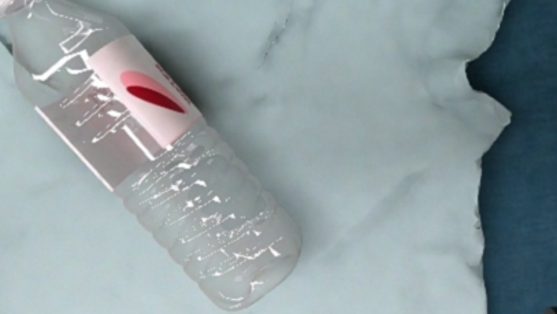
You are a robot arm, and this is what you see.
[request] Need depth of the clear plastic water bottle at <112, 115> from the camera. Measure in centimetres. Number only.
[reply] 35.2
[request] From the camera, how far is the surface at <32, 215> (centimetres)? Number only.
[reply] 43.9
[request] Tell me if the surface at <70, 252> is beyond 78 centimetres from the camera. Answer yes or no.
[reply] no
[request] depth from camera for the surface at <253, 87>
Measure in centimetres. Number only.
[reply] 40.3
